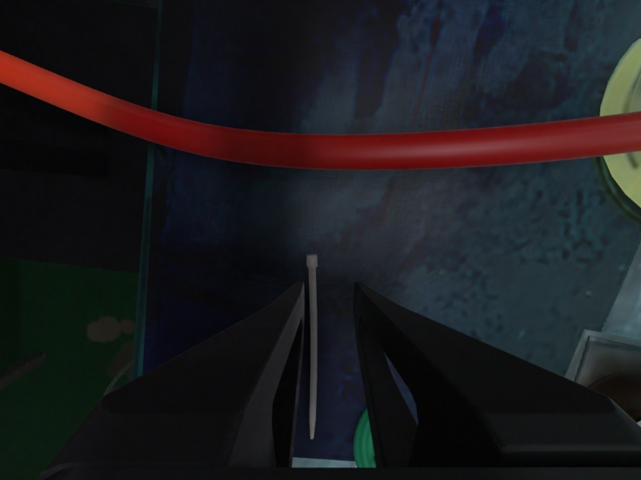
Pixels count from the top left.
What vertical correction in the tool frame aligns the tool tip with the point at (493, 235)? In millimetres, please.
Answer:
The up/down offset of the point at (493, 235) from the tool axis, in gripper coordinates, is 17 millimetres up.
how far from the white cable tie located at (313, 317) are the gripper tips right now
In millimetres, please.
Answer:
The distance separating the white cable tie located at (313, 317) from the fingertips is 24 millimetres.
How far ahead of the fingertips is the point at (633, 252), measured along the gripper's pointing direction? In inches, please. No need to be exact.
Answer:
Depth-wise, along the approach, the point at (633, 252) lies in front of the fingers by 1 inch.
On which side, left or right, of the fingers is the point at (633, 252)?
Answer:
To grasp the point at (633, 252), the jaws have to slide right.
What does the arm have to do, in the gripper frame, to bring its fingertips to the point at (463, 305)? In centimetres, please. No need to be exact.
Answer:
Measured from the fingertips in the gripper frame, the point at (463, 305) lies 7 centimetres right, 2 centimetres down and 2 centimetres forward.
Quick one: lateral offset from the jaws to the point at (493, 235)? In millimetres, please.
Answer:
The off-center distance of the point at (493, 235) from the gripper centerline is 78 millimetres right.
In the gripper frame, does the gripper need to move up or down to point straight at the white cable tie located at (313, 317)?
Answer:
To aim directly at the white cable tie located at (313, 317), the end effector must shift, in its own frame, down.
